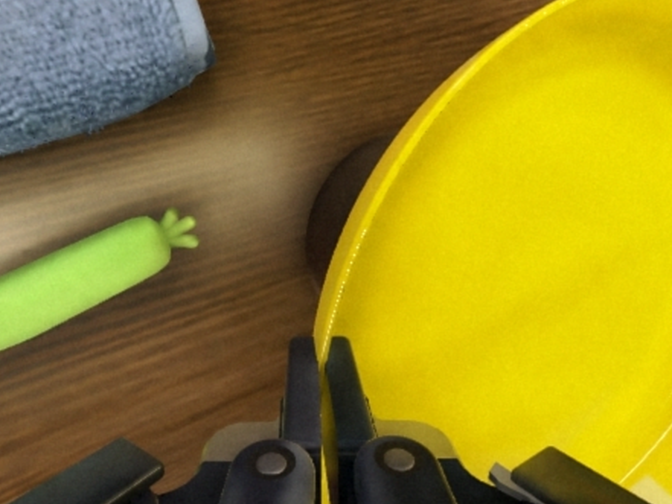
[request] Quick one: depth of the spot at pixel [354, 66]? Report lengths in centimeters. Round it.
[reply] approximately 20 centimeters
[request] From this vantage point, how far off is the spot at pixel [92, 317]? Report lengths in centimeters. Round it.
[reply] approximately 18 centimeters
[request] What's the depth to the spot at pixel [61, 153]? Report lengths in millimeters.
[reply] approximately 160 millimeters
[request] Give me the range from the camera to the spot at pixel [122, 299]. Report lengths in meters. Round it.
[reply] approximately 0.18 meters
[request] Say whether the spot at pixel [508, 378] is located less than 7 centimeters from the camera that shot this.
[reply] nope
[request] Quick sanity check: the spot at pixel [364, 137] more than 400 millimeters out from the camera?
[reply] nope
